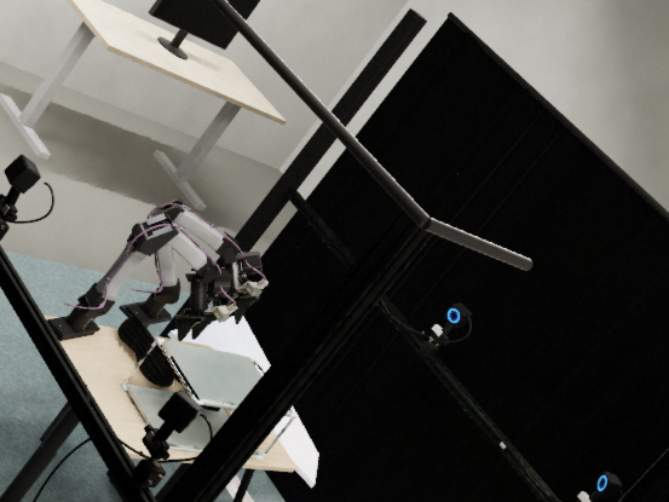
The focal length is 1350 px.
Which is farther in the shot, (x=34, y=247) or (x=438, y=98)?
(x=34, y=247)

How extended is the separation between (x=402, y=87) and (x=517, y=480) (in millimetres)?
1734

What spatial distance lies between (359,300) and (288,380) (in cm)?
21.9

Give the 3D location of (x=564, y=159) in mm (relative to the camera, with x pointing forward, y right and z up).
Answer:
(5103, 866, 346)

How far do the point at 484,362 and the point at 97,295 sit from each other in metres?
1.653

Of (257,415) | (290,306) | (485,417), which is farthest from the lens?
(290,306)

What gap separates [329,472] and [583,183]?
1.568 m

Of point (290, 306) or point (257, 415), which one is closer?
point (257, 415)

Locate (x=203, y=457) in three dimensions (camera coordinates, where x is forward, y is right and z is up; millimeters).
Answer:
(2756, -268, -424)

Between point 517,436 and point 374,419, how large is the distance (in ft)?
2.209

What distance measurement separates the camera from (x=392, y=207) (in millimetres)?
5570

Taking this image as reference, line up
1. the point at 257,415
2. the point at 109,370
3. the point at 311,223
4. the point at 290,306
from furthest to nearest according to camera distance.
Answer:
the point at 290,306 → the point at 311,223 → the point at 109,370 → the point at 257,415

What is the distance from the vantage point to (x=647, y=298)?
15.503 feet

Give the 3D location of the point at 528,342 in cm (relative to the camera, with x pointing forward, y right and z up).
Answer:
(503.7, 72.0, -34.2)

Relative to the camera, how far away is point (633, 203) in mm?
4877

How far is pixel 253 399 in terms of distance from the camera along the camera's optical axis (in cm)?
270.9

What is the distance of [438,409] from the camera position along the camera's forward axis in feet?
17.077

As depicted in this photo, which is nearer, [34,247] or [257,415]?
[257,415]

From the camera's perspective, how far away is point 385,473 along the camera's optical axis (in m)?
5.311

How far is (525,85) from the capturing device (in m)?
5.249

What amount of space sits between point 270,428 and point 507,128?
2.807 m

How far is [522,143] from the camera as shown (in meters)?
5.204

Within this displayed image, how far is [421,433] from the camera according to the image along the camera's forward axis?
5.238 m
